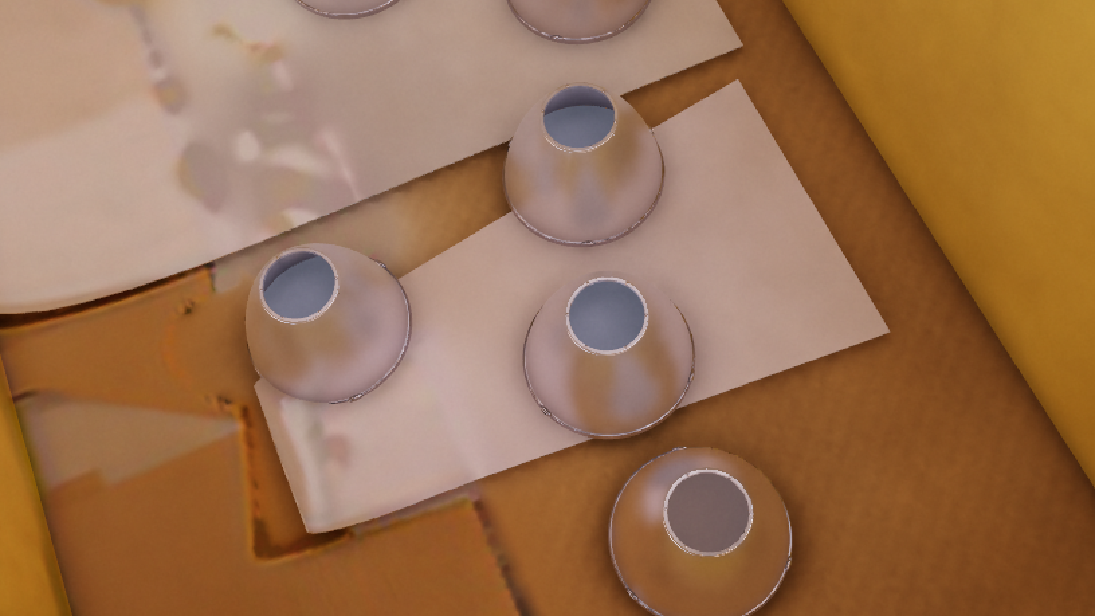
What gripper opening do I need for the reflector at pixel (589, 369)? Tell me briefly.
The reflector at pixel (589, 369) is roughly 6.8 cm across.
